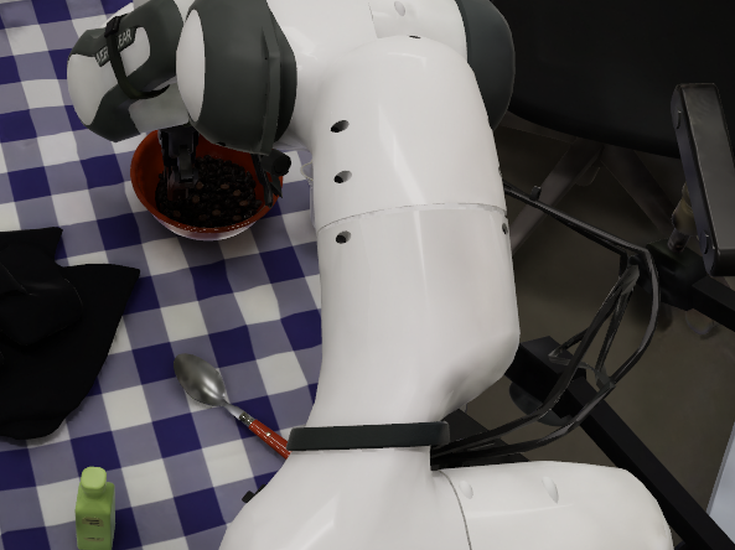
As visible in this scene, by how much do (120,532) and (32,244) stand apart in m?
0.337

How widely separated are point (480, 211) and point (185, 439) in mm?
702

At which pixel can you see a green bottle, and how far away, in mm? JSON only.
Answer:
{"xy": [102, 509], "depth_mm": 1252}

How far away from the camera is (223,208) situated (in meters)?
1.556

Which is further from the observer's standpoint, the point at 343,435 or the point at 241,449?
the point at 241,449

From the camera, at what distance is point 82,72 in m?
1.205

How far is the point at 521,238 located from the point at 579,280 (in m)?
0.197

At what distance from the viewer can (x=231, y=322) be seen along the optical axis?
148.8 cm

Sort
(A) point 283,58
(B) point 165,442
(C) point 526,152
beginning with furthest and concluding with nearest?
(C) point 526,152, (B) point 165,442, (A) point 283,58

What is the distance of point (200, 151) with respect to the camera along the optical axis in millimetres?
1596

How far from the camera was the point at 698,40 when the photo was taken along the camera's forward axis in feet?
7.292

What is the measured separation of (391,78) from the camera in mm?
777

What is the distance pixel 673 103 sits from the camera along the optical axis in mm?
1138

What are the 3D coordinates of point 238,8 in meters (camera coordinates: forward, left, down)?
(0.843, 0.077, -0.159)

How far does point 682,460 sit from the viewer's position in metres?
2.326

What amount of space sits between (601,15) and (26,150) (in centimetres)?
102.2

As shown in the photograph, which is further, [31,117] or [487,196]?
[31,117]

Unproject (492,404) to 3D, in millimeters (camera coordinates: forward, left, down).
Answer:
(2342, -207, 214)
